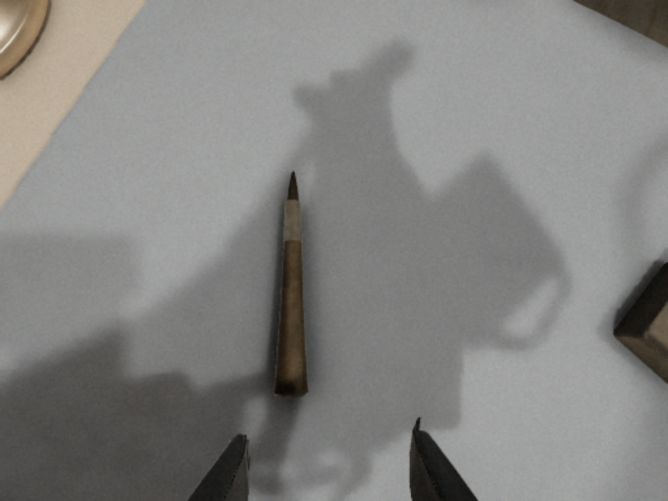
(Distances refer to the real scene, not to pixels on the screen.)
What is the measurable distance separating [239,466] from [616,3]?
0.303 meters

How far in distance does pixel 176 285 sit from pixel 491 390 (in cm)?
15.7

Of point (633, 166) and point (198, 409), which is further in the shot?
point (633, 166)

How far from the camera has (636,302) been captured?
174 mm

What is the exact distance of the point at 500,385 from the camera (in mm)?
164

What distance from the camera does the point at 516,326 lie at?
169 millimetres

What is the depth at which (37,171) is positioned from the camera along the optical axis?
167 millimetres

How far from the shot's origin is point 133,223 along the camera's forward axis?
16.5 centimetres

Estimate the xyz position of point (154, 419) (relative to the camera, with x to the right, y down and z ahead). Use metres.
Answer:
(-0.079, 0.074, 0.151)

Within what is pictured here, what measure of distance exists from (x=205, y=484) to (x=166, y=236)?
0.119m

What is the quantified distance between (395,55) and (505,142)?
0.077 metres

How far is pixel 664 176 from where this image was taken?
0.621ft

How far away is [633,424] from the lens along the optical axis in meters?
0.165

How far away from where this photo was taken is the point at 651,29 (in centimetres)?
20.5

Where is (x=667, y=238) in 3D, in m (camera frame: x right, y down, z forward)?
(0.177, -0.007, 0.183)

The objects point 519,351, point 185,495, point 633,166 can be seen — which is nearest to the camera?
point 185,495
